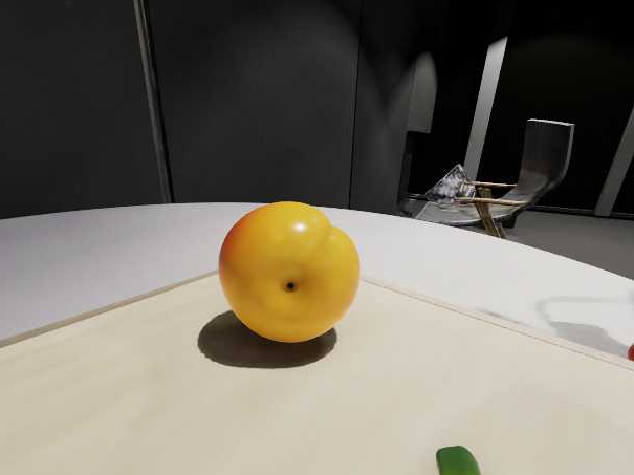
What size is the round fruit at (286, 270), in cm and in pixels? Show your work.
Physical size ≈ 5.7 cm
Endpoints: (234, 224), (340, 319)
Size in pixels = √((340 - 234)² + (319 - 224)²) = 142 px
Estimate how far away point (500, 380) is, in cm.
13.0
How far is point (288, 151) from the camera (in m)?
1.48
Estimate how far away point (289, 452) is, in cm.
10.0
